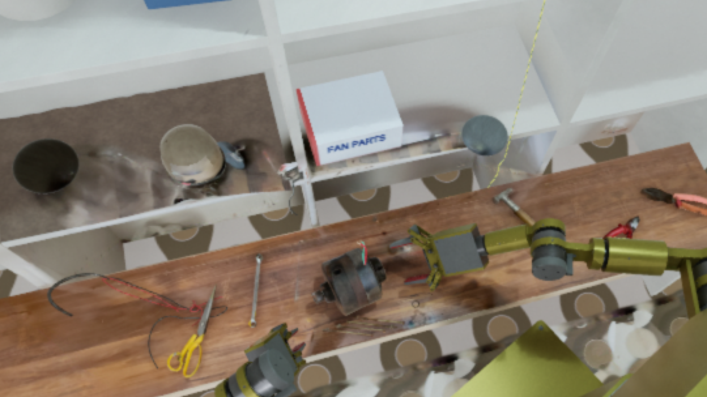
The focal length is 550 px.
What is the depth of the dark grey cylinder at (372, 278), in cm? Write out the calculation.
Actual size ≈ 11.7 cm
Edge pixels: (358, 248), (381, 296)
Size in the image = sqrt((381 - 358)^2 + (296 - 248)^2) = 53 px
Distance from the camera = focal length * actual size / size in the image = 550 * 11.7 / 53 = 121.4 cm
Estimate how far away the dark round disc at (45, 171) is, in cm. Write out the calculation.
Actual size ≈ 11.4 cm
Edge pixels: (45, 138), (45, 193)
Size in the image = 193 - 138 = 55 px
Distance from the camera = focal length * actual size / size in the image = 550 * 11.4 / 55 = 114.0 cm
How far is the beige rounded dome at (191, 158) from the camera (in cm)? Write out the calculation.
Actual size ≈ 12.8 cm
Edge pixels: (172, 129), (209, 185)
Size in the image = sqrt((209 - 172)^2 + (185 - 129)^2) = 67 px
Distance from the camera = focal length * actual size / size in the image = 550 * 12.8 / 67 = 105.1 cm
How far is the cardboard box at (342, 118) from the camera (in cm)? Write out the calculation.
Actual size ≈ 19.6 cm
Edge pixels: (305, 127), (395, 106)
Size in the image = sqrt((395 - 305)^2 + (127 - 106)^2) = 92 px
Distance from the camera = focal length * actual size / size in the image = 550 * 19.6 / 92 = 117.2 cm
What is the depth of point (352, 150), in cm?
118.2
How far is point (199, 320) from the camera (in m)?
1.259
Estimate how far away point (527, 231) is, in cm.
107.2
